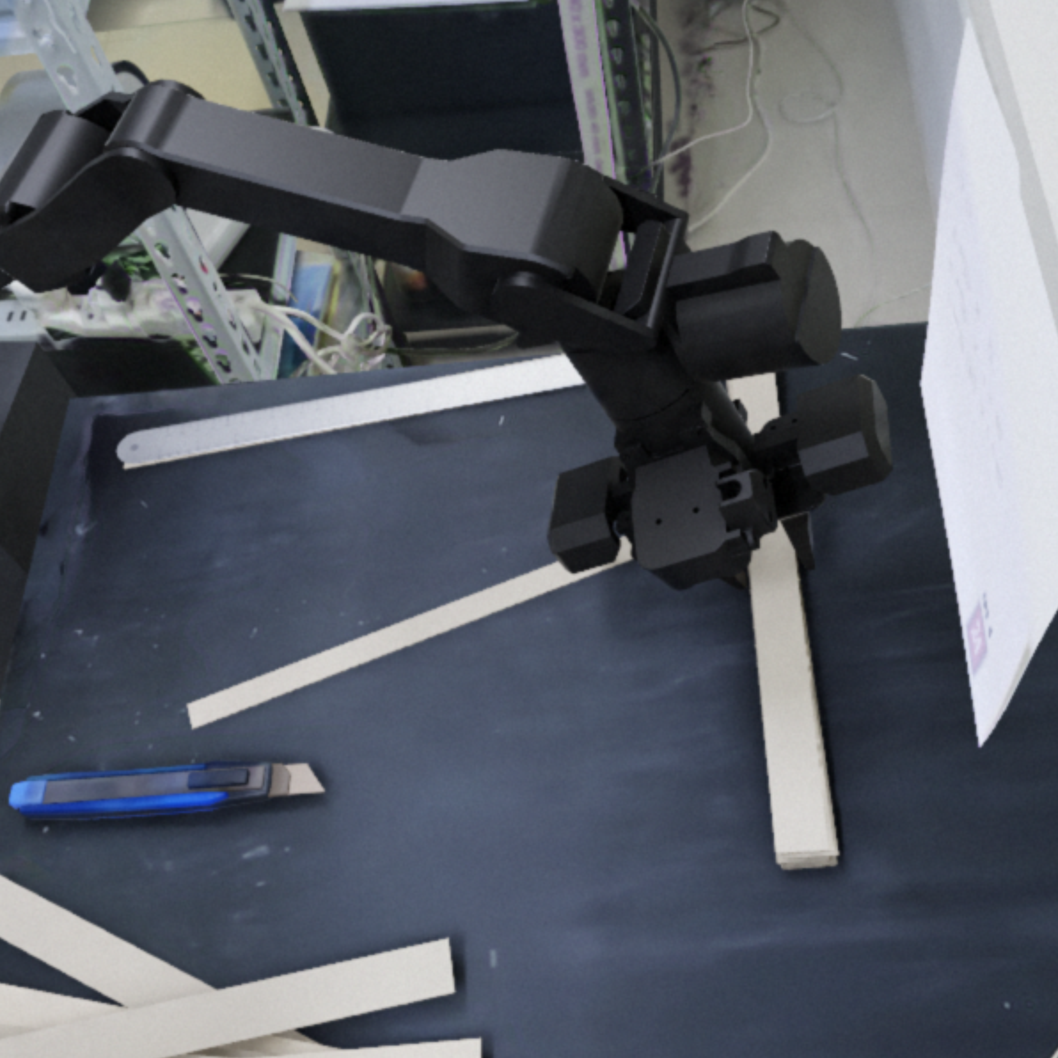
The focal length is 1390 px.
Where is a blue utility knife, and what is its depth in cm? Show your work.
Location: (82, 805)
Endpoints: (9, 802), (315, 777)
Size in pixels = √((315 − 9)² + (802 − 777)²) = 307 px
Real size ≈ 16.9 cm
Distance = focal length × real size / size in pixels = 1390 × 16.9 / 307 = 76.5 cm
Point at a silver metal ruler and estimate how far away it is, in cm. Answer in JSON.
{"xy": [487, 384], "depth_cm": 90.1}
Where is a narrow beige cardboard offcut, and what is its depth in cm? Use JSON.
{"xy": [409, 634], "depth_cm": 80.7}
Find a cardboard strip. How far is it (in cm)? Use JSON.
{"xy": [796, 742], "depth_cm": 72.5}
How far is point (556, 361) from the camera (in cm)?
90.5
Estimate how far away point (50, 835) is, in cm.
76.6
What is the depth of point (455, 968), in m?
0.70
